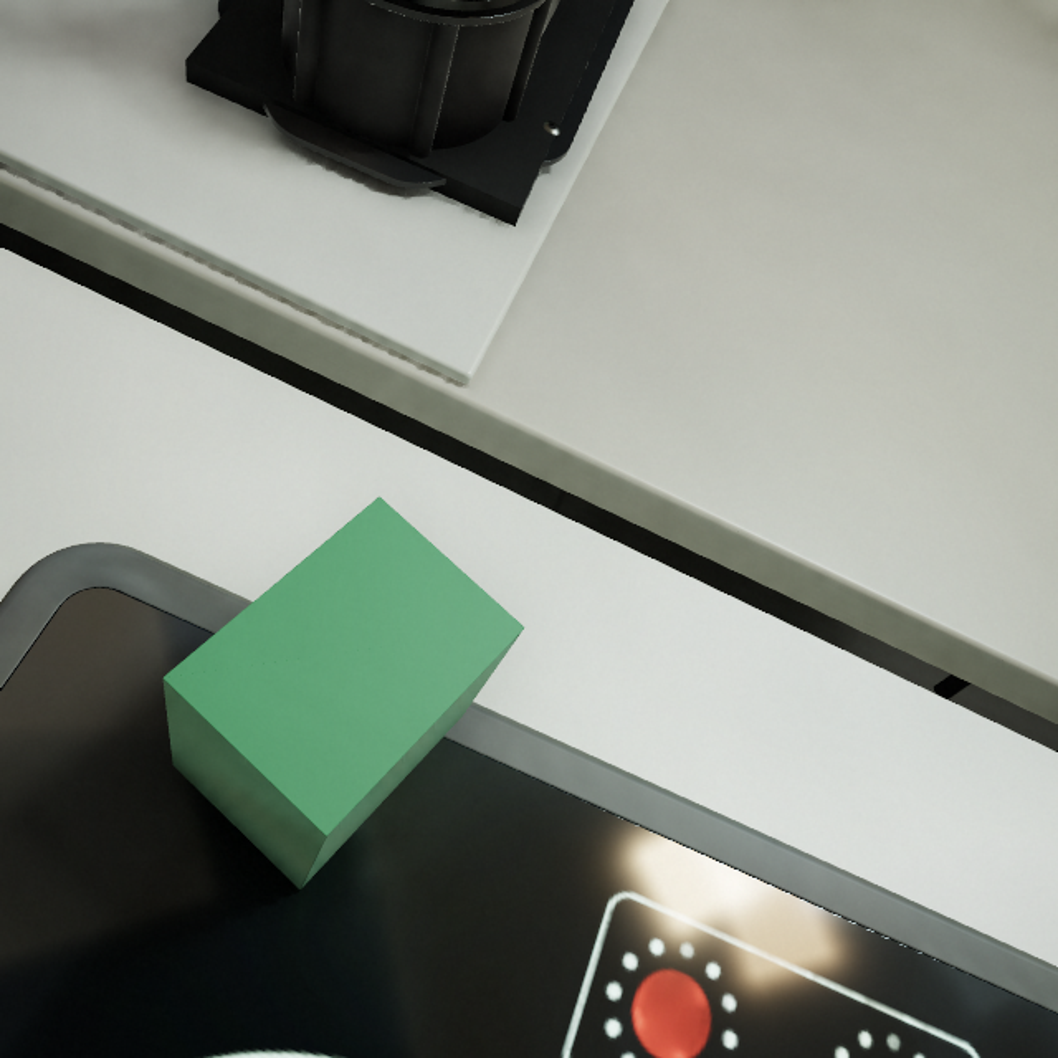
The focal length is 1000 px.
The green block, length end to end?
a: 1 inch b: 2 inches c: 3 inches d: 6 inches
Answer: b
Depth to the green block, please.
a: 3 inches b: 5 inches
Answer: b
